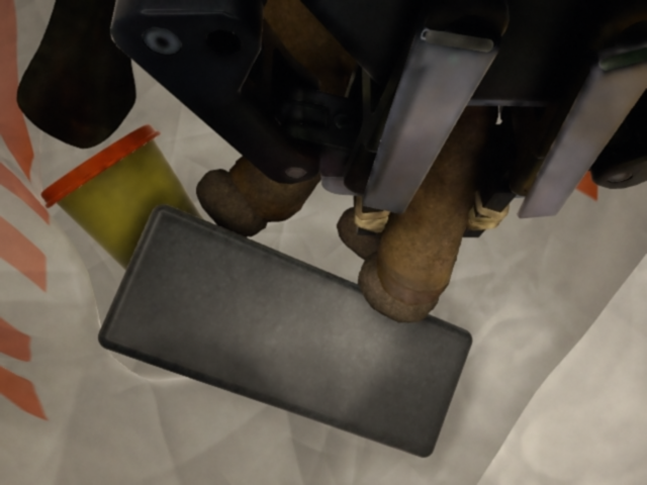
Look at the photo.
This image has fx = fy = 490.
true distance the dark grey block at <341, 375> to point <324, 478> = 2 inches
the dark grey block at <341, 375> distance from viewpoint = 7 inches
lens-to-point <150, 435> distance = 6 inches
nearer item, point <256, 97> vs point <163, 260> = point <256, 97>
